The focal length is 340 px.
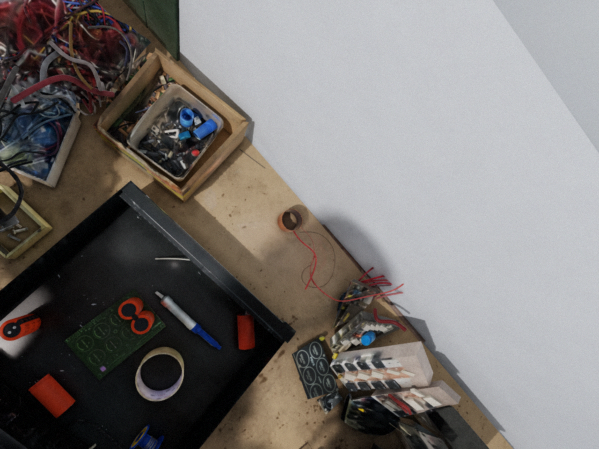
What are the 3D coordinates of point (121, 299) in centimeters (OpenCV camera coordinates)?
(-36.1, 15.1, 68.1)

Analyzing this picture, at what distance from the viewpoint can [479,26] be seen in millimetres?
291

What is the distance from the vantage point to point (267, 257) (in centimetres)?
79.7

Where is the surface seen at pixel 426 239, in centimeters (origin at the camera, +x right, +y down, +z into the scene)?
(21.5, 2.6, 56.9)

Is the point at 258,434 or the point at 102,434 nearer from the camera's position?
the point at 102,434

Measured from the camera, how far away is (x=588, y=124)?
284 millimetres

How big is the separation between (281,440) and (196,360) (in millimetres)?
270

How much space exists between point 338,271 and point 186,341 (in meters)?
0.39

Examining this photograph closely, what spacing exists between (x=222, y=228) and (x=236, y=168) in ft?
0.49

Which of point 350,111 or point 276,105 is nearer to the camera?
point 350,111

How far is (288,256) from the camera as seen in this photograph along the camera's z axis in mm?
815

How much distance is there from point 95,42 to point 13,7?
139 mm

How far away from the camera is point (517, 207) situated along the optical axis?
1.286 ft

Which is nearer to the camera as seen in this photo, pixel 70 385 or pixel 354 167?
pixel 354 167

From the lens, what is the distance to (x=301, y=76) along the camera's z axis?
50.8 centimetres

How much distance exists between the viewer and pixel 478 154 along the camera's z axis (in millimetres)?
380

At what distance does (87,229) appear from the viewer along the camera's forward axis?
650 millimetres
